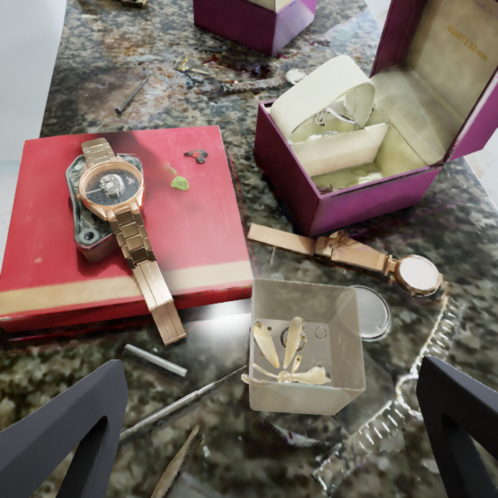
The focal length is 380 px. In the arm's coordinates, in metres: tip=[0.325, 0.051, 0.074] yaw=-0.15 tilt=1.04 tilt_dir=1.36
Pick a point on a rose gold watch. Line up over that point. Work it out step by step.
Rose gold watch: pixel (415, 282)
Going straight down, the gripper lands at: (243, 439)
Gap right in the picture ≈ 0.122 m
Gap up in the picture ≈ 0.101 m
Picture right, in the arm's axes = (cos(yaw), sin(yaw)) = (cos(-0.15), sin(-0.15)) = (0.989, -0.149)
Picture up, in the arm's axes = (-sin(yaw), cos(yaw)) = (0.149, 0.989)
Move = gap right * picture right + gap up * picture up = 0.122 * (0.989, -0.149) + 0.101 * (0.149, 0.989) = (0.136, 0.082) m
Goal = tip + move = (0.325, 0.051) + (0.136, 0.082) = (0.461, 0.133) m
Distance to move = sqrt(0.136^2 + 0.082^2) = 0.159 m
Lined up already (within 0.02 m)? 0.159 >= 0.02, so no
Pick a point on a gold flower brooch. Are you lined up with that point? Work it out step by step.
Gold flower brooch: pixel (324, 378)
Going straight down, the gripper lands at: (243, 439)
Gap right in the picture ≈ 0.046 m
Gap up in the picture ≈ 0.029 m
Picture right, in the arm's axes = (cos(yaw), sin(yaw)) = (cos(-0.15), sin(-0.15)) = (0.989, -0.149)
Picture up, in the arm's axes = (-sin(yaw), cos(yaw)) = (0.149, 0.989)
Move = gap right * picture right + gap up * picture up = 0.046 * (0.989, -0.149) + 0.029 * (0.149, 0.989) = (0.050, 0.022) m
Goal = tip + move = (0.325, 0.051) + (0.050, 0.022) = (0.375, 0.073) m
Distance to move = sqrt(0.050^2 + 0.022^2) = 0.055 m
Lined up (within 0.02 m)? 0.055 >= 0.02, so no
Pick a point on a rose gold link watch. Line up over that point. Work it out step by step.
Rose gold link watch: pixel (103, 180)
Going straight down, the gripper lands at: (243, 439)
Gap right in the picture ≈ -0.097 m
Gap up in the picture ≈ 0.146 m
Picture right, in the arm's axes = (cos(yaw), sin(yaw)) = (cos(-0.15), sin(-0.15)) = (0.989, -0.149)
Picture up, in the arm's axes = (-sin(yaw), cos(yaw)) = (0.149, 0.989)
Move = gap right * picture right + gap up * picture up = -0.097 * (0.989, -0.149) + 0.146 * (0.149, 0.989) = (-0.074, 0.159) m
Goal = tip + move = (0.325, 0.051) + (-0.074, 0.159) = (0.251, 0.210) m
Distance to move = sqrt((-0.074)^2 + 0.159^2) = 0.175 m
Lined up already (within 0.02 m)? 0.175 >= 0.02, so no
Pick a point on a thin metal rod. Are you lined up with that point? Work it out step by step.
Thin metal rod: pixel (145, 356)
Going straight down, the gripper lands at: (243, 439)
Gap right in the picture ≈ -0.061 m
Gap up in the picture ≈ 0.045 m
Picture right, in the arm's axes = (cos(yaw), sin(yaw)) = (cos(-0.15), sin(-0.15)) = (0.989, -0.149)
Picture up, in the arm's axes = (-sin(yaw), cos(yaw)) = (0.149, 0.989)
Move = gap right * picture right + gap up * picture up = -0.061 * (0.989, -0.149) + 0.045 * (0.149, 0.989) = (-0.054, 0.054) m
Goal = tip + move = (0.325, 0.051) + (-0.054, 0.054) = (0.271, 0.105) m
Distance to move = sqrt((-0.054)^2 + 0.054^2) = 0.076 m
Lined up (within 0.02 m)? 0.076 >= 0.02, so no
